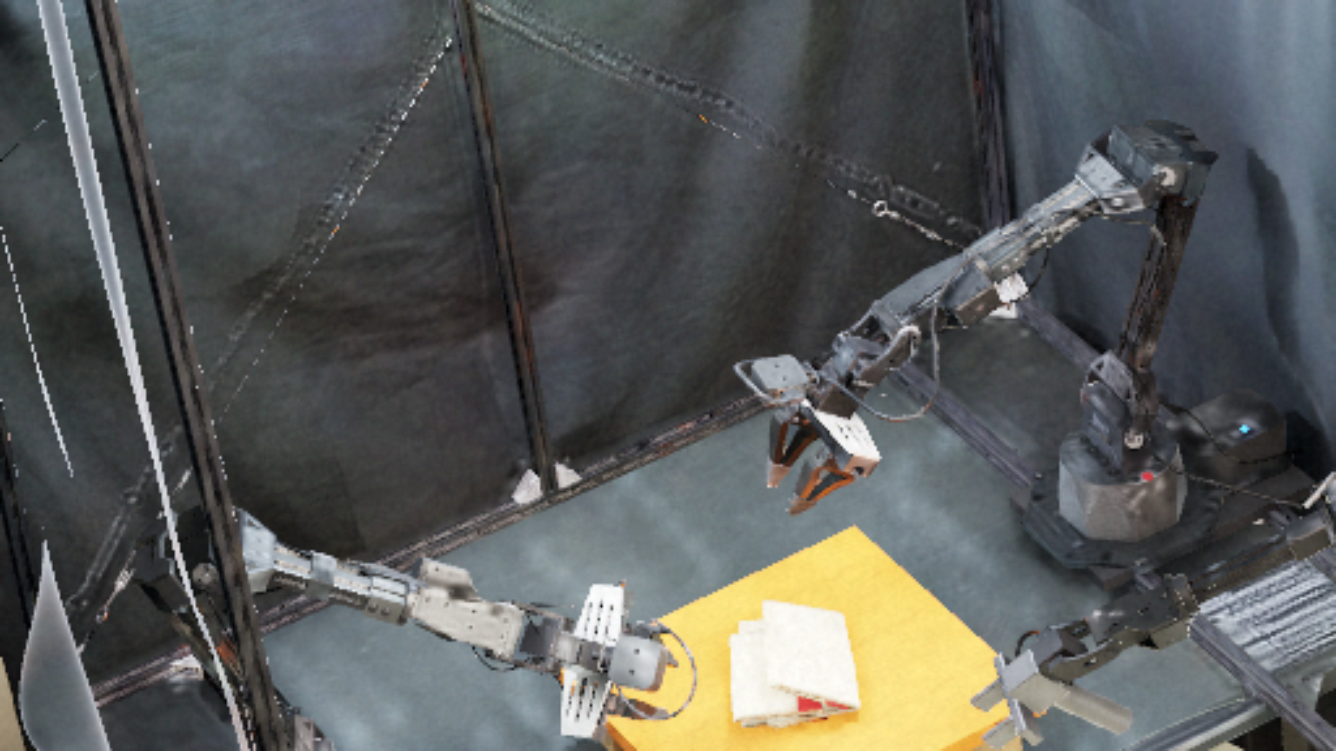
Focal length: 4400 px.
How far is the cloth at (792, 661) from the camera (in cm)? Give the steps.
Real span ≈ 12.0 cm
Edge pixels: (731, 667), (850, 656)
Apparent span = sqrt((850 - 731)^2 + (667 - 656)^2) = 120 px
Depth = focal length * real span / apparent span = 4400 * 12.0 / 120 = 440.0 cm
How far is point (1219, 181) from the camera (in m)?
4.602
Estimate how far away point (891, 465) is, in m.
4.820
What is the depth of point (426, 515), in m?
4.796
